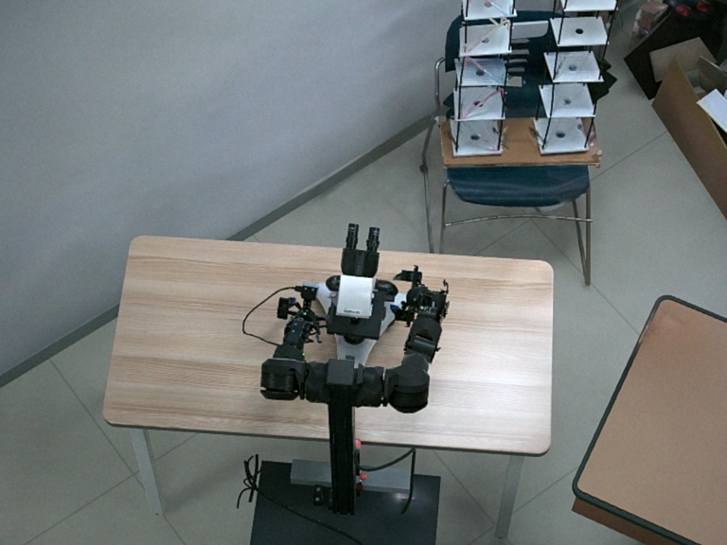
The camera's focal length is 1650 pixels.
- Is the spot at (x=412, y=540) nearer than 40 feet to the camera or not?
= yes
- What depth would a depth sensor at the camera report for the spot at (x=655, y=290)? [feet] Just the number.
= 18.0
- Kindly provide the distance between the spot at (x=515, y=407) and the spot at (x=364, y=517). [feet] Just the number.
= 1.7
- Taking depth into account, what's the distance between the spot at (x=412, y=540) and the spot at (x=724, y=162)? [feet] Just the number.
= 5.9
- If you measured straight from the spot at (x=655, y=290) to the spot at (x=229, y=331) with a ruler, what would you get? [feet] Just the number.
= 5.3
